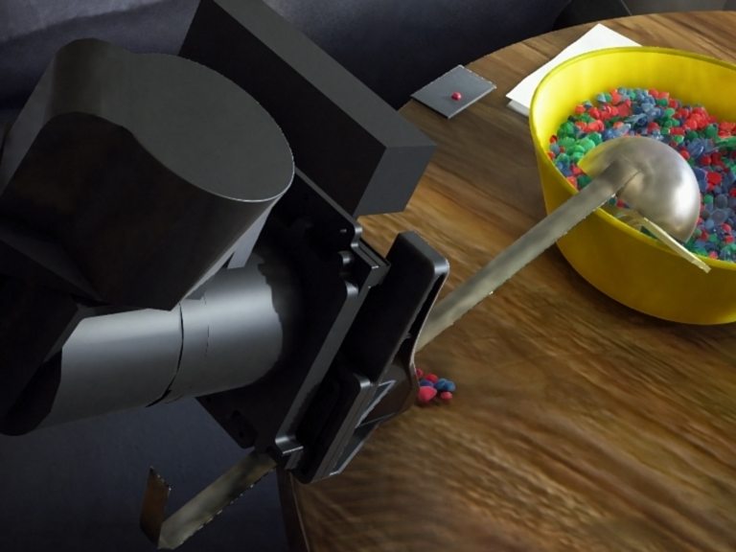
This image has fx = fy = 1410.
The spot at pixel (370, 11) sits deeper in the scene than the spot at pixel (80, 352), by 145.2 centimeters.
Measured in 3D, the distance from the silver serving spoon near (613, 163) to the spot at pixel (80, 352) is 31.1 centimeters.
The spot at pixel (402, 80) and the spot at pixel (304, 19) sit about 18.4 centimeters from each other.
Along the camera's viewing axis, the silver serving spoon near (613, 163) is 64.0 centimeters out.
